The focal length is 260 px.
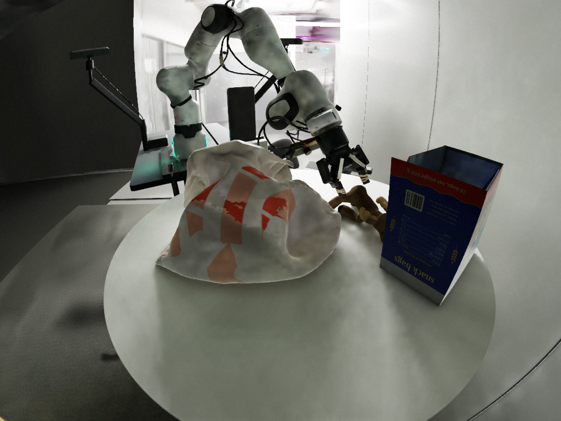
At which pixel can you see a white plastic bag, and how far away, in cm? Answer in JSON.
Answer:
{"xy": [277, 215], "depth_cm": 45.1}

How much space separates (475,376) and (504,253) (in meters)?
0.485

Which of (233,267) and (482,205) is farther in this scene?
(233,267)

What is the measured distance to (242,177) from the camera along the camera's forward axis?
461 millimetres

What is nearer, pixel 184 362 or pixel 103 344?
pixel 184 362

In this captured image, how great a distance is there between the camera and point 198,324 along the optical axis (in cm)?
37.7

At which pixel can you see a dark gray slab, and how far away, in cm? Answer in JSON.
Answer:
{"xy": [238, 114], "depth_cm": 105.2}

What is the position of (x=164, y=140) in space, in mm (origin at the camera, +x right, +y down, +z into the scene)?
(-637, -385, 1300)

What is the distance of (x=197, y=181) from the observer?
0.629 m

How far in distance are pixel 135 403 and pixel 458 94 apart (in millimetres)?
2165

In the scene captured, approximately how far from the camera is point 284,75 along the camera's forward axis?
0.724 m

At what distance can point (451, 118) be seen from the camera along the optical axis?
889mm

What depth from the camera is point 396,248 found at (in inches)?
17.46

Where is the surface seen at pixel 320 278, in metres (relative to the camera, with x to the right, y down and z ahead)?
(0.076, 0.128, 0.476)

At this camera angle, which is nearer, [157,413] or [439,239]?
[439,239]

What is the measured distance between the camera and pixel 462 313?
0.366m

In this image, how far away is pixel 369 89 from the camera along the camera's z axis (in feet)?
5.962

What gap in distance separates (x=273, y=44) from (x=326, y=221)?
0.505m

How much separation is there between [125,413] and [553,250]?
1930 millimetres
